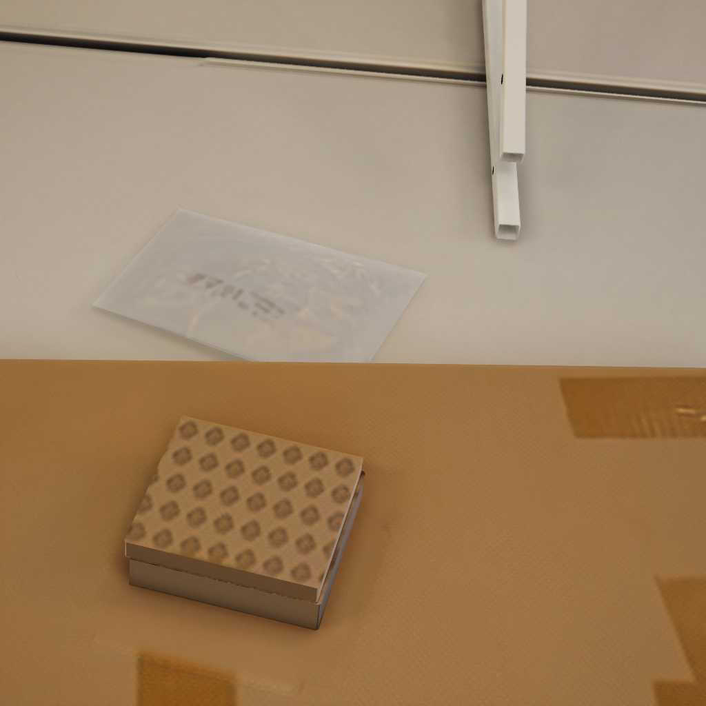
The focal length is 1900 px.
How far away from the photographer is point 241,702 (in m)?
0.961

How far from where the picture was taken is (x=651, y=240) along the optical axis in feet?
4.270

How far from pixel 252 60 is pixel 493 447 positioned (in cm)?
42.6

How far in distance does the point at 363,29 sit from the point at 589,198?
0.229 m

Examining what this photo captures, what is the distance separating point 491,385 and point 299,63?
36.3cm

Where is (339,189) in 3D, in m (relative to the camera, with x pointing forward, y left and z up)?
(1.307, 0.009, 0.113)

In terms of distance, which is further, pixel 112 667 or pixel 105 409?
pixel 105 409

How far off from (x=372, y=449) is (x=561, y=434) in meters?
0.115

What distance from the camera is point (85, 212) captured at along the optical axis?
4.170 ft

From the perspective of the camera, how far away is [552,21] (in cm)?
144.6

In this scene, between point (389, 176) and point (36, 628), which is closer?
point (36, 628)

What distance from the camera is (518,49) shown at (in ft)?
4.262

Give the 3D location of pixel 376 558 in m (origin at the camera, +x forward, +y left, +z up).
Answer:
(1.038, -0.013, -0.112)

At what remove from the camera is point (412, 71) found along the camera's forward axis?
1.403m

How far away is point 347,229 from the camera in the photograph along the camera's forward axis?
128.3 cm

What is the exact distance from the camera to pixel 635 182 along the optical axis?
1338 millimetres

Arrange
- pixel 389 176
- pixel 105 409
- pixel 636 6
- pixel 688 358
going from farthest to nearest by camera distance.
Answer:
pixel 636 6 → pixel 389 176 → pixel 688 358 → pixel 105 409
